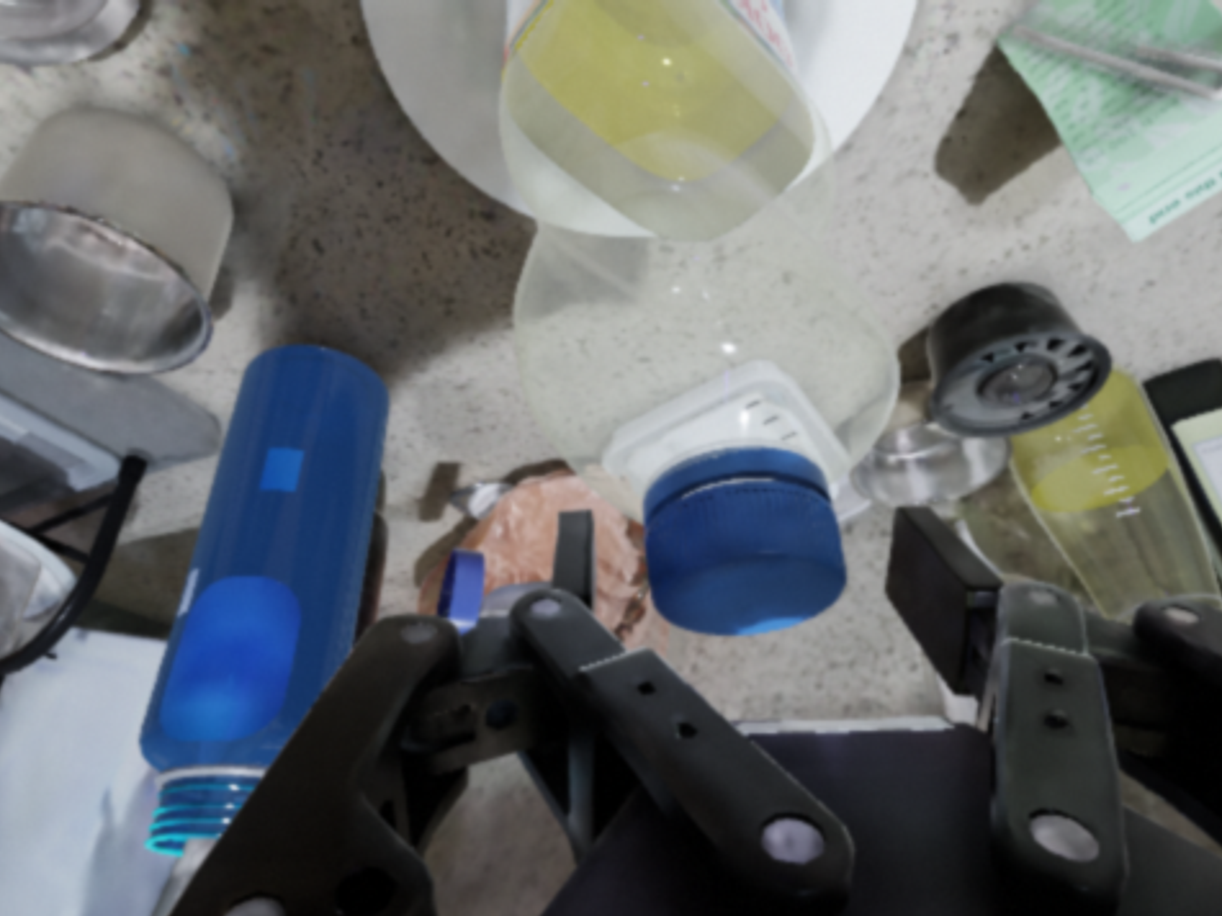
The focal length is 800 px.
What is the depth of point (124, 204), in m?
0.341
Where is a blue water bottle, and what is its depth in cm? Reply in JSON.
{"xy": [268, 562], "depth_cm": 41.3}
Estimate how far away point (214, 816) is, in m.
0.357
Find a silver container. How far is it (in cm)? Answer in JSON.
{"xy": [106, 235], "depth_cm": 42.7}
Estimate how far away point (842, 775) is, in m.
0.092
